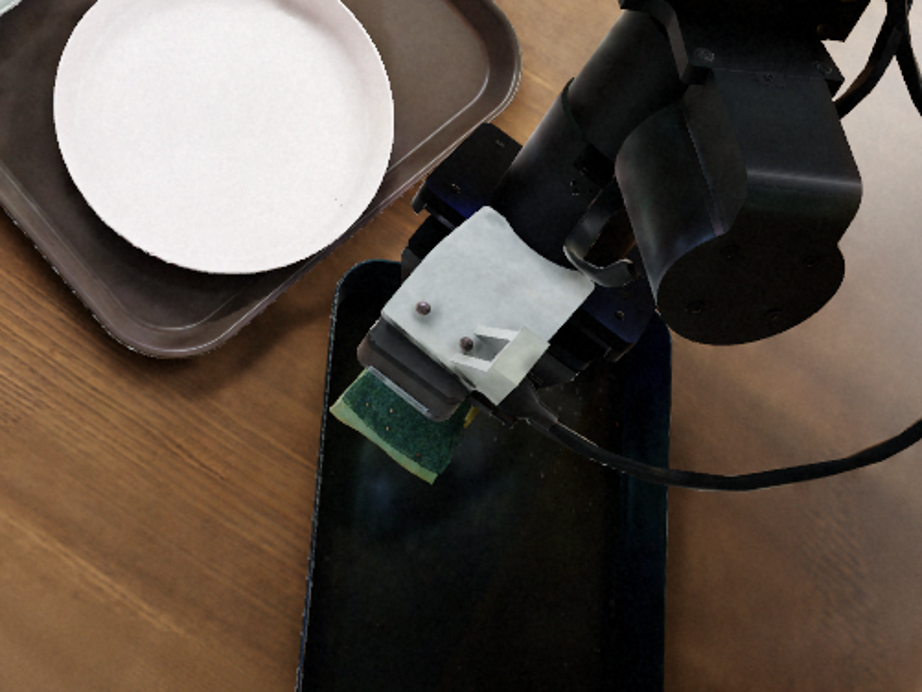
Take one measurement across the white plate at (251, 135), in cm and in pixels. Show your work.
True size ≈ 18.3 cm
Edges: (110, 227), (337, 0)
Size in the image = √((337 − 110)² + (227 − 0)²) = 321 px
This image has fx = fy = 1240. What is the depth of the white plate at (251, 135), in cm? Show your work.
Distance = focal length × true size / size in the image = 1240 × 18.3 / 321 = 70.7 cm
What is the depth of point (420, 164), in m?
0.691
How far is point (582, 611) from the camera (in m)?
0.655
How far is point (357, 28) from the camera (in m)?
0.694
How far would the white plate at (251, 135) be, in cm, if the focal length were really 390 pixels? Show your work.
Distance = focal length × true size / size in the image = 390 × 18.3 / 321 = 22.2 cm
